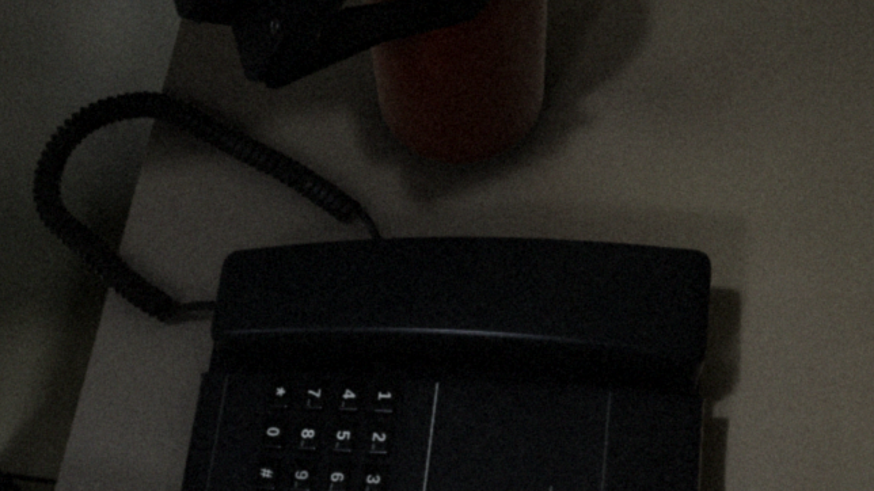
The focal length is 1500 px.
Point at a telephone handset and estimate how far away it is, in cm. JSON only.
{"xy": [382, 286], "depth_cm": 56.6}
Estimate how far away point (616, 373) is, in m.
0.564
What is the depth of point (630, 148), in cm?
65.3
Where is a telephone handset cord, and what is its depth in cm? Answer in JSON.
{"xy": [315, 182], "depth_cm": 64.7}
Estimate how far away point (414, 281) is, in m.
0.563
